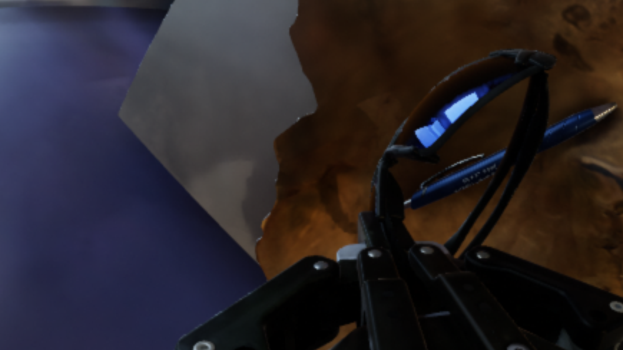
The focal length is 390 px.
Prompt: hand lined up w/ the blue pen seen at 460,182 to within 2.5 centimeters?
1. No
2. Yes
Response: 1. No

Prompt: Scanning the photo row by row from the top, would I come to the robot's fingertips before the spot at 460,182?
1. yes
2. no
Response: 2. no

